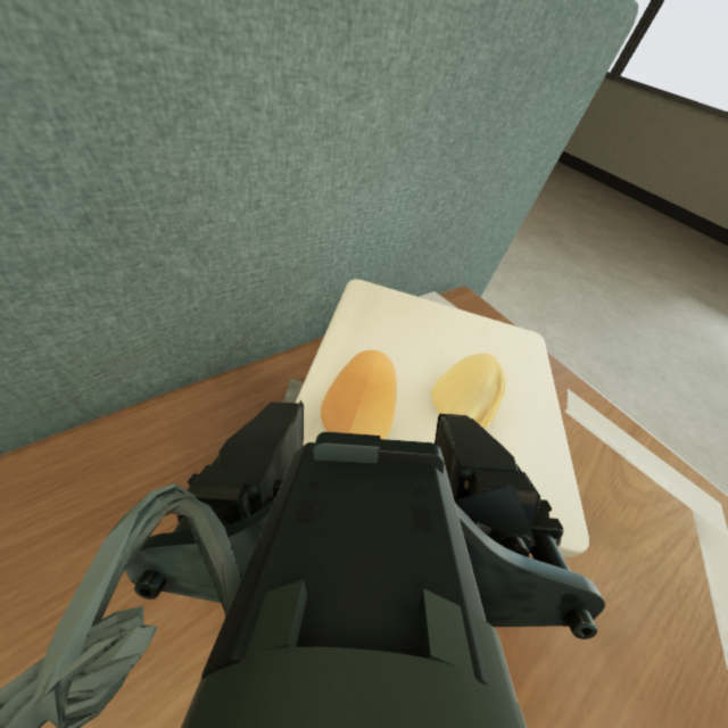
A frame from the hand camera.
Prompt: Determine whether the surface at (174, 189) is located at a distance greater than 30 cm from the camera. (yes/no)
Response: no

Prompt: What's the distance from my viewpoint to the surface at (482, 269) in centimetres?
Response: 49.0 cm

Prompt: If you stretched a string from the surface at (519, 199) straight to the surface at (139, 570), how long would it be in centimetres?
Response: 48.3 cm

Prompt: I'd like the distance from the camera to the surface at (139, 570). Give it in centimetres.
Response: 7.2 cm

